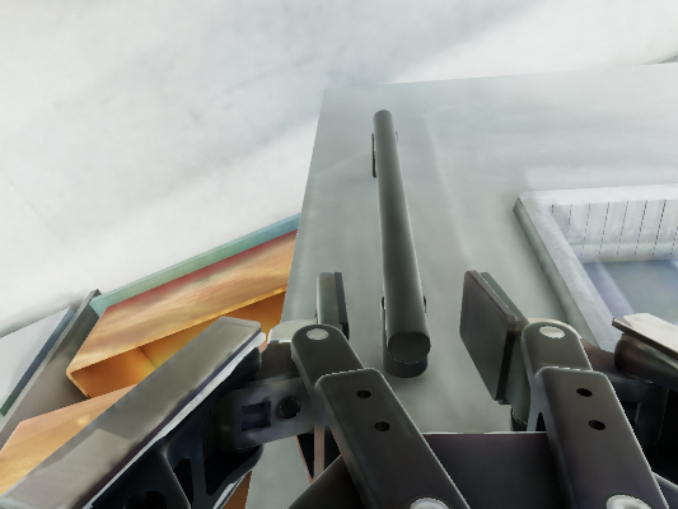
Find the depth of pixel 27,229.

64.7 centimetres.

How far away from the viewer does pixel 537,42 sit?

52.9 centimetres.

Estimate the camera's range to pixel 508,434.

9.8 centimetres.

I need to know: is pixel 317,197 nearer the camera than pixel 342,418 is?

No.

Which sits further from the lens, pixel 457,402 or pixel 550,220?

Pixel 550,220.

